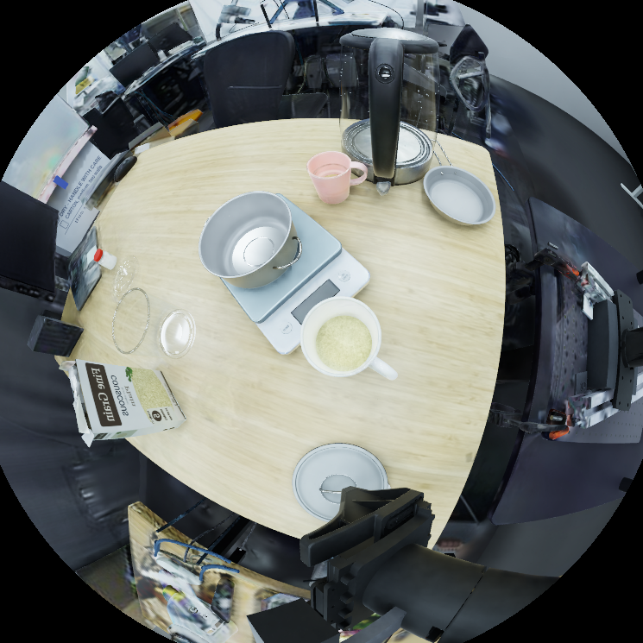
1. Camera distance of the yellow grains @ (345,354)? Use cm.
26.0 centimeters
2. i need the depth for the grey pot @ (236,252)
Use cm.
31.2 centimeters
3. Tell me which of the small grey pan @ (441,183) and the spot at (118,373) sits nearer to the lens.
the spot at (118,373)
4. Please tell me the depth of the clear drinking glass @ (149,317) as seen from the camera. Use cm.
23.1 centimeters
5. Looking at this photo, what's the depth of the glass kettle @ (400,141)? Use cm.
24.3 centimeters
